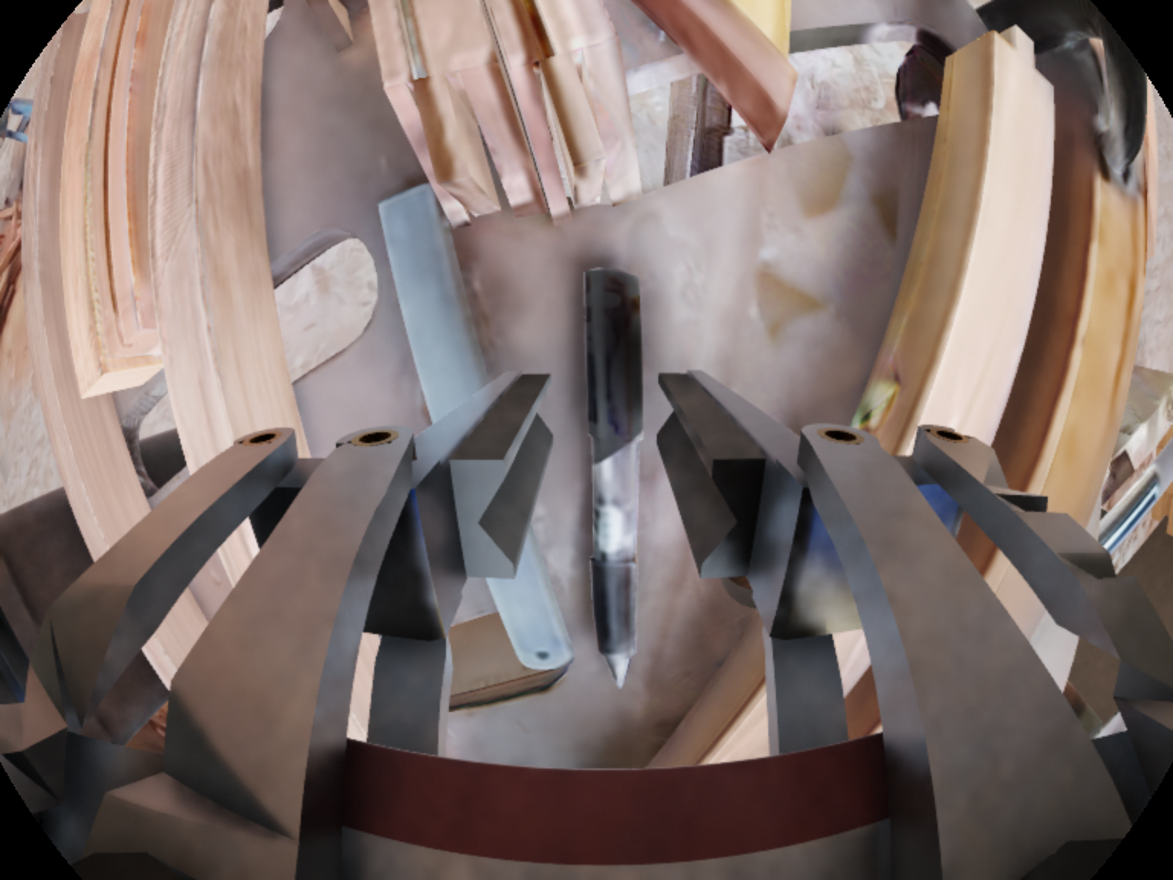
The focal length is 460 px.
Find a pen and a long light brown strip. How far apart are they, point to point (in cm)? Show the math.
Pen: pixel (614, 301), depth ≈ 11.9 cm
Long light brown strip: pixel (193, 255), depth ≈ 9.3 cm
Gap in the image plane ≈ 12.5 cm
Depth gap = 11.9 - 9.3 = 2.6 cm
Straight-line distance = √(gap in the image plane² + depth gap²) = √(12.5² + 2.6²) = 12.8 cm
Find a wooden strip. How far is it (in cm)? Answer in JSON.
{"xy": [90, 375], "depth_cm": 10.1}
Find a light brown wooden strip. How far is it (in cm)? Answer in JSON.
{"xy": [978, 222], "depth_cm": 8.9}
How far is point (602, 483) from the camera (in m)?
0.132
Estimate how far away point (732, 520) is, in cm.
6.4
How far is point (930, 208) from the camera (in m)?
0.110
